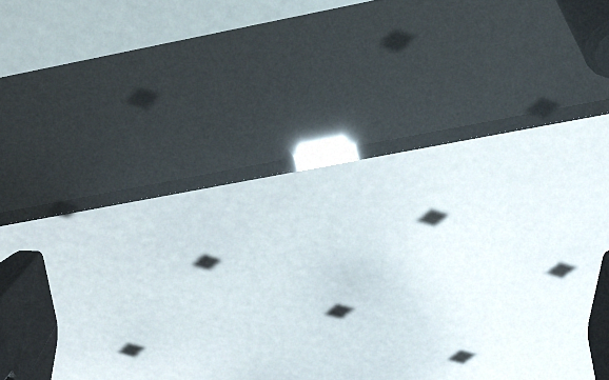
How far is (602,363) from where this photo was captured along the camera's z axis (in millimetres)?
113

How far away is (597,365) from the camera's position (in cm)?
11.4

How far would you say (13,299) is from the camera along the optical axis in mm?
101

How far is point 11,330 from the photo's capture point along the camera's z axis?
10.1cm

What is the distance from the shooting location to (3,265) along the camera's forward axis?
0.105 meters

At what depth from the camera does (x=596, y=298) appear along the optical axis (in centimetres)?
11.4

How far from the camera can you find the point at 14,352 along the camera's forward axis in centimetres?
10.2
